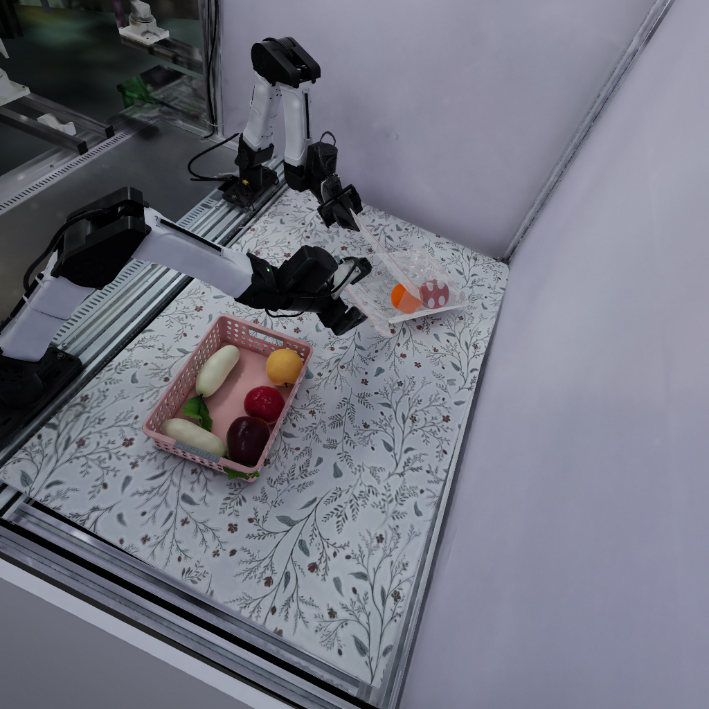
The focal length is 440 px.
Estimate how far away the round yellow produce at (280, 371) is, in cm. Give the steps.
True span ≈ 7.8 cm
Opposite edges: (274, 384), (292, 349)
Span in pixels = √((292 - 274)² + (384 - 349)²) = 39 px
Depth = focal length · true span / span in pixels = 440 · 7.8 / 39 = 88.0 cm
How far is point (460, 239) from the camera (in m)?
1.41
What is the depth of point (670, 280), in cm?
44.5
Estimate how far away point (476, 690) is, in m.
0.47
